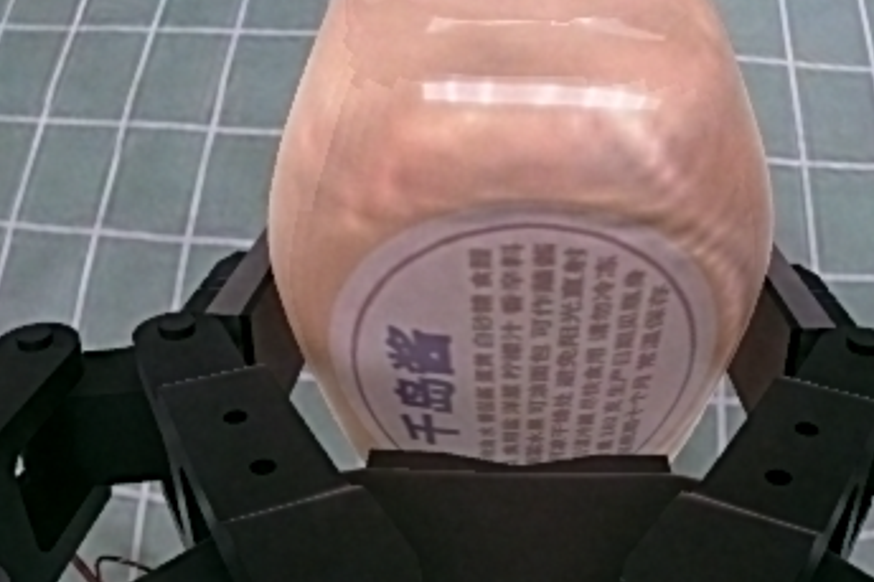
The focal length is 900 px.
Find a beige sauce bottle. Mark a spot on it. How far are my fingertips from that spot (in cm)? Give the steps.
Where the fingertips would meet: at (517, 280), depth ≈ 15.5 cm
Beige sauce bottle: at (562, 100), depth ≈ 9.3 cm
Forward = object depth - fingertip depth = 9.3 - 15.5 = -6.2 cm
Right of the fingertips ≈ 0.5 cm
Down from the fingertips ≈ -2.7 cm
Total distance = √(forward² + right² + down²) = √((-6.2)² + 0.5² + (-2.7)²) = 6.8 cm
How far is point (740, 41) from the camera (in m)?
0.37
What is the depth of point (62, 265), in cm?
31.1
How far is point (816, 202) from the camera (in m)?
0.34
